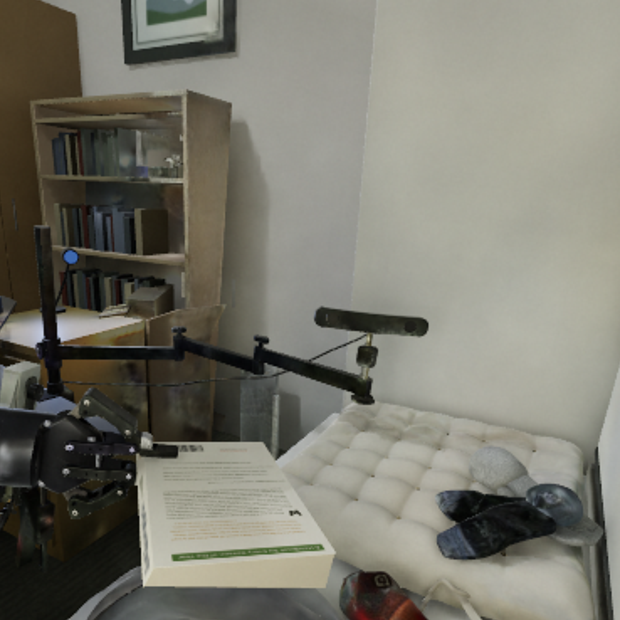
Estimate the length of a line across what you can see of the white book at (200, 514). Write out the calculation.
Physical size ≈ 14.3 cm
Edge pixels: (139, 514), (310, 514)
Size in the image = 310 - 139 = 171 px
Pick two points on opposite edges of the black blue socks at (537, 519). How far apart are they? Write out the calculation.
Physical size ≈ 13.9 cm
Edge pixels: (455, 525), (583, 516)
Size in the image = sqrt((583 - 455)^2 + (525 - 516)^2) = 128 px
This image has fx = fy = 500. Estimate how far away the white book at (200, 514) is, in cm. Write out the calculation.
Depth = focal length * physical size / size in the image = 500 * 14.3 / 171 = 41.8 cm
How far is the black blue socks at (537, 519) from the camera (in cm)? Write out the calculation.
Depth = focal length * physical size / size in the image = 500 * 13.9 / 128 = 54.3 cm
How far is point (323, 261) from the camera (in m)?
2.090
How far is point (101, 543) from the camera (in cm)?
174.3
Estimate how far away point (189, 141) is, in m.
1.859
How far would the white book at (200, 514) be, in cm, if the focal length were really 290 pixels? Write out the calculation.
Depth = focal length * physical size / size in the image = 290 * 14.3 / 171 = 24.3 cm
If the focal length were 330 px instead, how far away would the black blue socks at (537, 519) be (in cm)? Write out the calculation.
Depth = focal length * physical size / size in the image = 330 * 13.9 / 128 = 35.8 cm
